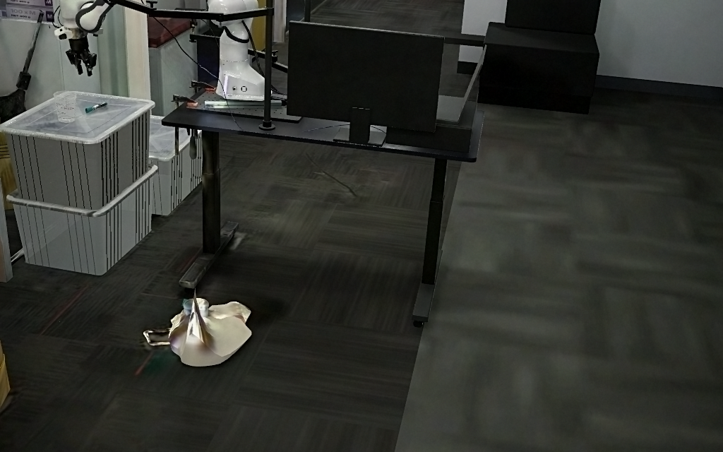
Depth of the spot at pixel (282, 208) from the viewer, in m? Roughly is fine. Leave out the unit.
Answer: 4.5
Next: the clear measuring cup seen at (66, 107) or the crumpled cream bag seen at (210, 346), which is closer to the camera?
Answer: crumpled cream bag
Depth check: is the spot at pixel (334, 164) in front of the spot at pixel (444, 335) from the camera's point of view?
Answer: no
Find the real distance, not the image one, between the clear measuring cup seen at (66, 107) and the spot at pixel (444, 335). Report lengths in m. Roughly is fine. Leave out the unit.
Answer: 1.8
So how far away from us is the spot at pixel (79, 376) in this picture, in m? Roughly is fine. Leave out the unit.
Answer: 3.1
